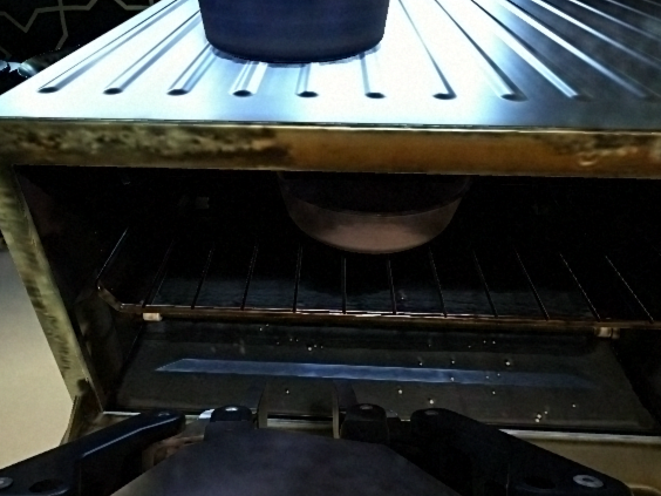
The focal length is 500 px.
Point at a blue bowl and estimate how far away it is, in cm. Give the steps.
Pixel: (246, 15)
Opposite edges: (198, 0), (390, 0)
Span in pixels = 390 - 198 = 192 px
Real span ≈ 9.5 cm
Distance from the camera = focal length × real span / span in pixels = 500 × 9.5 / 192 = 24.7 cm
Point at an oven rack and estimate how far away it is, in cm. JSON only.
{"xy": [362, 316], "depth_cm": 24.8}
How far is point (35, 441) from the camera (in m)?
0.36
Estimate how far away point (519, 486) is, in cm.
9.8
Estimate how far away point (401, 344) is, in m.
0.34
